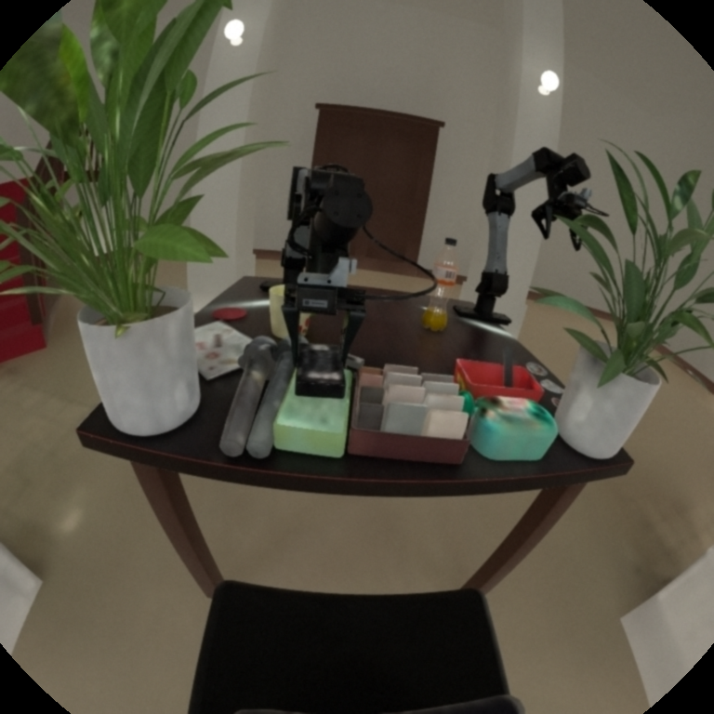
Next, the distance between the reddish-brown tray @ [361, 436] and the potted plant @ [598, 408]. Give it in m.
Just about 0.344 m.

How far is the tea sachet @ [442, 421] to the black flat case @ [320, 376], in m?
roughly 0.151 m

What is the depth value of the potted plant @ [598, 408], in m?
Looks like 0.358 m.

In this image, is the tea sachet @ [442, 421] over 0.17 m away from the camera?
Yes.

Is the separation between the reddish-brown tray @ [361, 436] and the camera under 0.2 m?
No.

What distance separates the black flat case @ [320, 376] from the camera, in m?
About 0.359 m.

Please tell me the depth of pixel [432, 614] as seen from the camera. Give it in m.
About 0.367 m from the camera.

